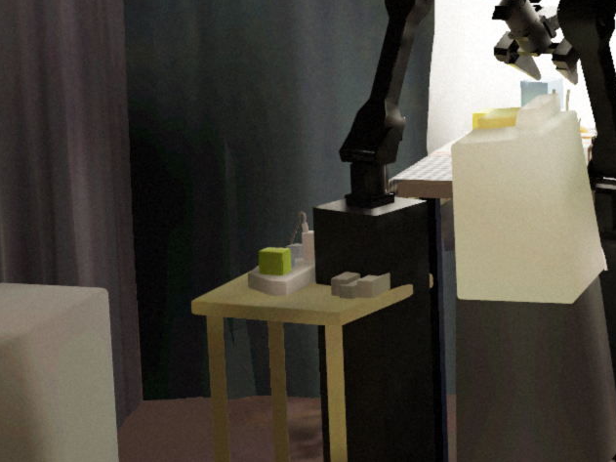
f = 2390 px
The spot at (568,228) sits 3.51 meters from the camera.
Seen from the camera, the box at (507,116) lies at a depth of 3.58 meters.
The depth of the spot at (527,193) is 3.47 meters.
The z-distance from the camera to the spot at (571,21) is 3.65 meters.
The spot at (516,122) lies at a distance from the box at (507,116) of about 0.04 meters.
The spot at (516,122) is at a depth of 3.54 meters.
The distance between the lens and the spot at (609,64) is 3.70 meters.
